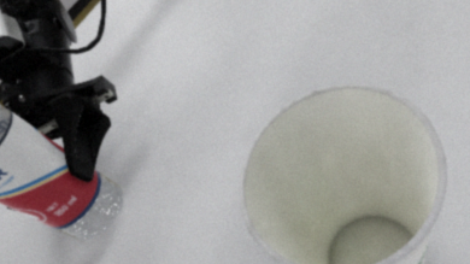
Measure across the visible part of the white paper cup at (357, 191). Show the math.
Physical size ≈ 8.2 cm
Edge pixels: (244, 158), (438, 216)
Size in pixels = √((438 - 244)² + (216 - 158)²) = 202 px
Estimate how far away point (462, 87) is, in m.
0.282
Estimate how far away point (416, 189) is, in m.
0.179
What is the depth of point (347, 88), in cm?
16.3
